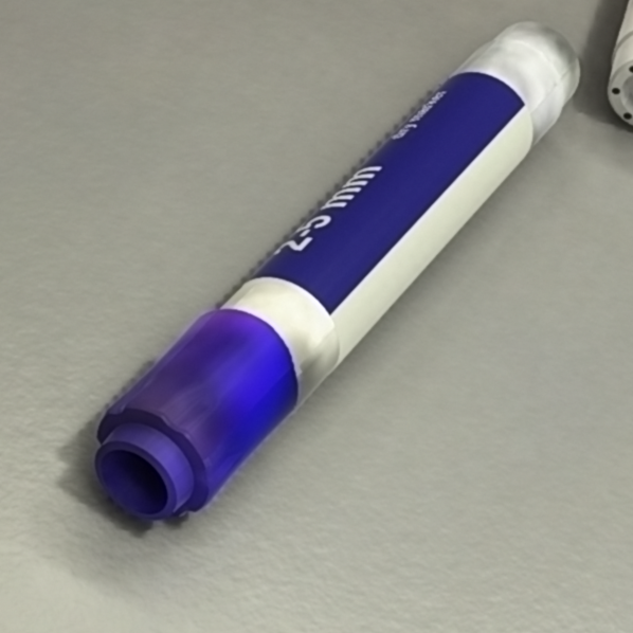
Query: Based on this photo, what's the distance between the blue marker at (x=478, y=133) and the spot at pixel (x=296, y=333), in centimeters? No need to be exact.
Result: 6 cm
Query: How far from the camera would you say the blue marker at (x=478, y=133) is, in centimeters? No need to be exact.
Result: 35 cm
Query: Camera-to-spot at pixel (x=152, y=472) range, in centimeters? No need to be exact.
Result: 31 cm
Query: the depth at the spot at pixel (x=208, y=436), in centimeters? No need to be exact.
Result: 30 cm
